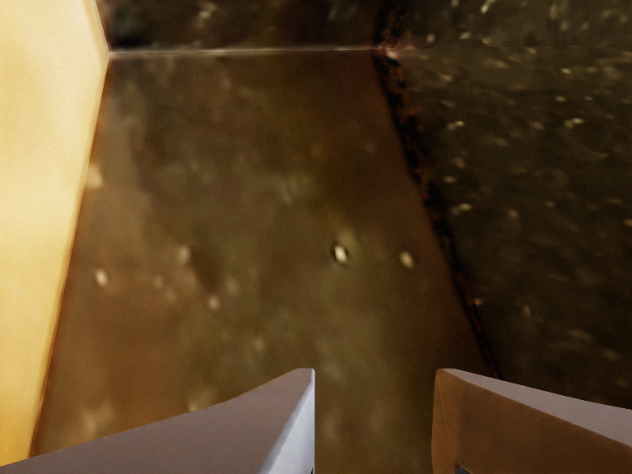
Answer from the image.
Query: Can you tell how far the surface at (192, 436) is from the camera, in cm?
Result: 4.2 cm
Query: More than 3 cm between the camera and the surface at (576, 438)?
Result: yep
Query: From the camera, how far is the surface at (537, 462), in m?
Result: 0.053 m
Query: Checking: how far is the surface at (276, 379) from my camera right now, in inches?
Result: 3.0 in
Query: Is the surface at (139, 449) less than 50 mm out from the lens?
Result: yep
